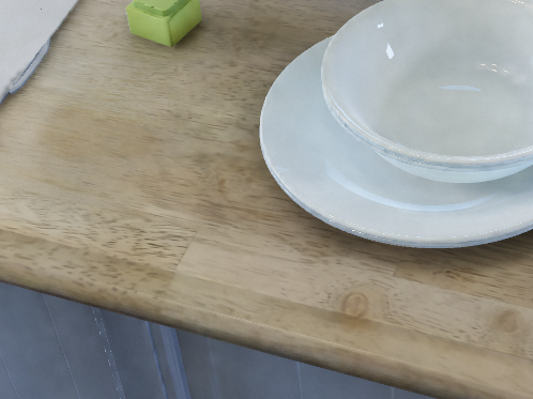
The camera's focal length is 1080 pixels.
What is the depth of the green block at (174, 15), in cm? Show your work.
True size ≈ 4.3 cm
Opposite edges: (132, 1), (198, 23)
Size in the image = √((198 − 132)² + (23 − 1)²) = 70 px
Depth = focal length × true size / size in the image = 1080 × 4.3 / 70 = 66.3 cm
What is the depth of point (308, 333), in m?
0.479
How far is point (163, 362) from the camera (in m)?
0.587
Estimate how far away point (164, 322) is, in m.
0.504
